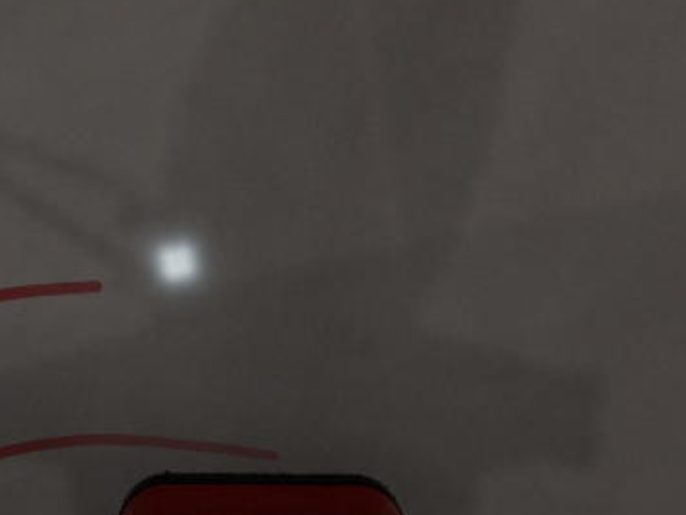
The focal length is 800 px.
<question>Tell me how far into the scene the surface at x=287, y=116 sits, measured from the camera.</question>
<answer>8.1 inches.</answer>
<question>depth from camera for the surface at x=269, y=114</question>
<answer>8.1 inches.</answer>
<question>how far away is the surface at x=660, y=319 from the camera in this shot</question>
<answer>9.1 inches or so.</answer>
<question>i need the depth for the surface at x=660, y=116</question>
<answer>Somewhere near 8.8 inches.</answer>
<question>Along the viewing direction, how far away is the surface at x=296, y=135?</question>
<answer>It's roughly 8.1 inches from the lens.</answer>
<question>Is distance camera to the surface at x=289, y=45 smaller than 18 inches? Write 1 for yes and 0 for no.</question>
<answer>1</answer>
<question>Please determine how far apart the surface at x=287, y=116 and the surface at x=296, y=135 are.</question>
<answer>Roughly 0.2 inches.</answer>
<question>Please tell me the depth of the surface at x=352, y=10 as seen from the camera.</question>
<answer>8.1 inches from the camera.</answer>
